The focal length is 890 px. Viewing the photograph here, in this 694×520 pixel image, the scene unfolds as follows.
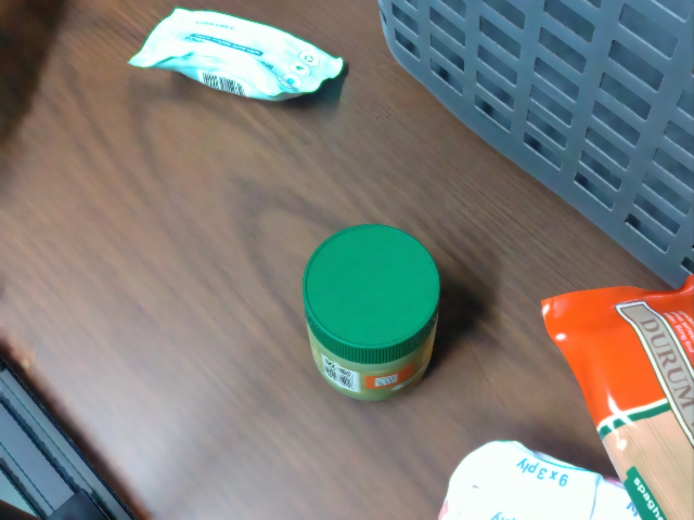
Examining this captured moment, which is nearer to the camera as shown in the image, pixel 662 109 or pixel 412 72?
pixel 662 109

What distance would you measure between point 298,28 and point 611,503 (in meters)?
0.372

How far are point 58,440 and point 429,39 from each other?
29.3 cm

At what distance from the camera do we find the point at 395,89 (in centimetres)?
57.5

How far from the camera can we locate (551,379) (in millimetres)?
482

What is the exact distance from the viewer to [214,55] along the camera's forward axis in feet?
1.779

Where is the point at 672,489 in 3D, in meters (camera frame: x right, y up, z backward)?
(0.114, -0.080, -0.310)

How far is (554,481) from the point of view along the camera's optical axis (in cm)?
38.3

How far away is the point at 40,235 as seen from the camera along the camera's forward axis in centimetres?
53.3

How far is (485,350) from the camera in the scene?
1.611 ft

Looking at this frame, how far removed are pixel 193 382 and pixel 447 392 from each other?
0.139 meters

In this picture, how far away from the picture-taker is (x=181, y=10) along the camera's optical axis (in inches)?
23.43

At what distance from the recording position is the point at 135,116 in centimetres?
57.1

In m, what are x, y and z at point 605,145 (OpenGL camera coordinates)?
(0.151, 0.067, -0.518)

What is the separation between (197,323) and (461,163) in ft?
0.617

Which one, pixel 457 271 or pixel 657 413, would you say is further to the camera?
pixel 457 271

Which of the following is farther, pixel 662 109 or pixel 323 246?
pixel 323 246
